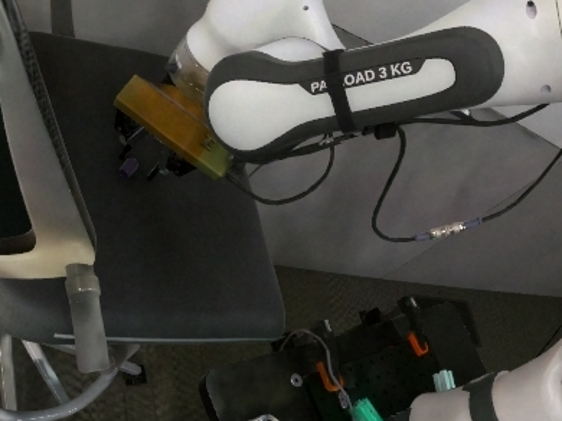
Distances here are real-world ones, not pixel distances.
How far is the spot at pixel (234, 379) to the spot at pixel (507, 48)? 0.508 m.
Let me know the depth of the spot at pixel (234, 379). 0.692 m.
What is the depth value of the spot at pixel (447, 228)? 0.648 m.
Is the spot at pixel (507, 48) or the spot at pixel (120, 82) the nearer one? The spot at pixel (507, 48).
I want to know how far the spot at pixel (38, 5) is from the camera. 0.844 m.
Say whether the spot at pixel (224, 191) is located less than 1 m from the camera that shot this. Yes.
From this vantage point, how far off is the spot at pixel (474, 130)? 1.413 m.
